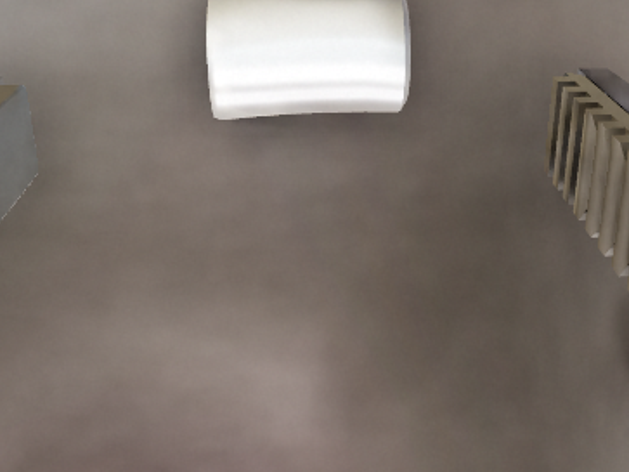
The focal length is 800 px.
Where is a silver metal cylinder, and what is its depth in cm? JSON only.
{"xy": [300, 47], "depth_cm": 11.1}
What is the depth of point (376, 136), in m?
0.133
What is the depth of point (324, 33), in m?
0.112
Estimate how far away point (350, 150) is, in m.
0.133
